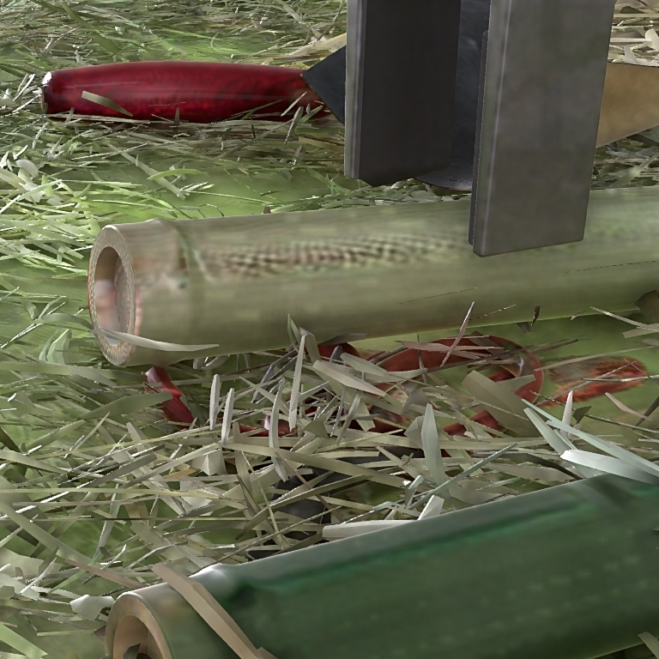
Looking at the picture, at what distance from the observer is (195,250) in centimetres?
41.9

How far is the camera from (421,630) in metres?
0.30

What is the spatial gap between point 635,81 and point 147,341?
220mm

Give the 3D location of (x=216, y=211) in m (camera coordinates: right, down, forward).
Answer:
(-0.034, -0.036, 0.560)

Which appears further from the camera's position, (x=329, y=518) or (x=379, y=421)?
(x=379, y=421)

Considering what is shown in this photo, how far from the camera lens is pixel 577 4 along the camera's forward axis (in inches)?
16.19

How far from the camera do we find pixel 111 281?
0.44 metres

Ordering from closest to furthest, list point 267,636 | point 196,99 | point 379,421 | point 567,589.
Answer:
point 267,636 → point 567,589 → point 379,421 → point 196,99

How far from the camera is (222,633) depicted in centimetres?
28.6

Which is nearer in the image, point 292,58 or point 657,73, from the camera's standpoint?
point 657,73

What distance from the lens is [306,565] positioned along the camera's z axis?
0.31 metres

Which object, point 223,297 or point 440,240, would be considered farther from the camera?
point 440,240

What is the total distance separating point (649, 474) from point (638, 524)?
1.6 centimetres

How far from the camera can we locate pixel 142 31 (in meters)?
0.76

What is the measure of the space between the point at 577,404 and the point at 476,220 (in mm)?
54

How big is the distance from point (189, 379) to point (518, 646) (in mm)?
140

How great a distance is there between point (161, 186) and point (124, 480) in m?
0.21

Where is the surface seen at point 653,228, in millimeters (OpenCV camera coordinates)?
(85, -26, 481)

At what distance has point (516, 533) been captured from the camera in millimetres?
321

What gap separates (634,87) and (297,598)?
28.2 cm

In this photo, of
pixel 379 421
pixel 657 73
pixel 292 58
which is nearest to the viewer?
pixel 379 421

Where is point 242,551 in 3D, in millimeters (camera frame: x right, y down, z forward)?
(-16, 41, 338)

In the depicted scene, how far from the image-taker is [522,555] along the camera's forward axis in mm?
318
